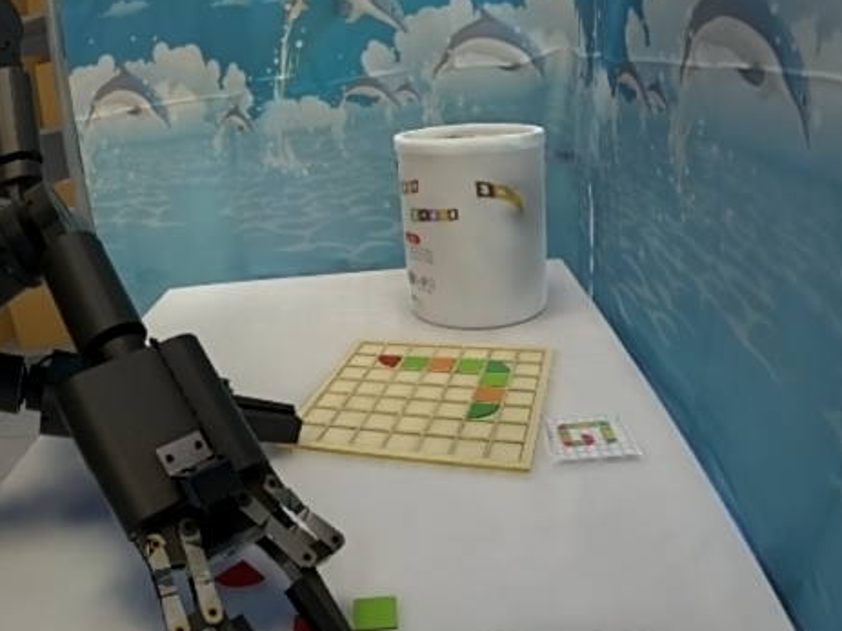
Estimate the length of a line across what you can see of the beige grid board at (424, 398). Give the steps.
True size ≈ 22.2 cm
Edge pixels: (314, 389), (541, 409)
Size in the image = √((541 − 314)² + (409 − 389)²) = 228 px
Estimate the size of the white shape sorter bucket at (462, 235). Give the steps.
True size ≈ 20.4 cm
Edge pixels: (471, 153), (478, 330)
Size in the image = √((478 − 471)² + (330 − 153)²) = 177 px
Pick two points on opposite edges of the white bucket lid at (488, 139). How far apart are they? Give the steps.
True size ≈ 17.0 cm
Edge pixels: (395, 139), (545, 139)
Size in the image = 545 − 395 = 150 px
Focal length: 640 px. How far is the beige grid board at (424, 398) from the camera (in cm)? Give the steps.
Depth = focal length × true size ÷ size in the image = 640 × 22.2 ÷ 228 = 62.3 cm
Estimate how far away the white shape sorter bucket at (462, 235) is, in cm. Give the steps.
Depth = focal length × true size ÷ size in the image = 640 × 20.4 ÷ 177 = 73.8 cm
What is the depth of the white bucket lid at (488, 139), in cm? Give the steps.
Depth = focal length × true size ÷ size in the image = 640 × 17.0 ÷ 150 = 72.5 cm
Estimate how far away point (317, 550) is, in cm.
34.0
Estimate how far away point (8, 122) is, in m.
0.602
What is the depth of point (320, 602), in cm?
32.4
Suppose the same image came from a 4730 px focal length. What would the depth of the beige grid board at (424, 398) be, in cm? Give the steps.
Depth = focal length × true size ÷ size in the image = 4730 × 22.2 ÷ 228 = 460.6 cm
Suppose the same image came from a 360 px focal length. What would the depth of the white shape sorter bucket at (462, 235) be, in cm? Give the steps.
Depth = focal length × true size ÷ size in the image = 360 × 20.4 ÷ 177 = 41.5 cm
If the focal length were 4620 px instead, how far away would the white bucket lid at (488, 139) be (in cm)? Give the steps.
Depth = focal length × true size ÷ size in the image = 4620 × 17.0 ÷ 150 = 523.6 cm
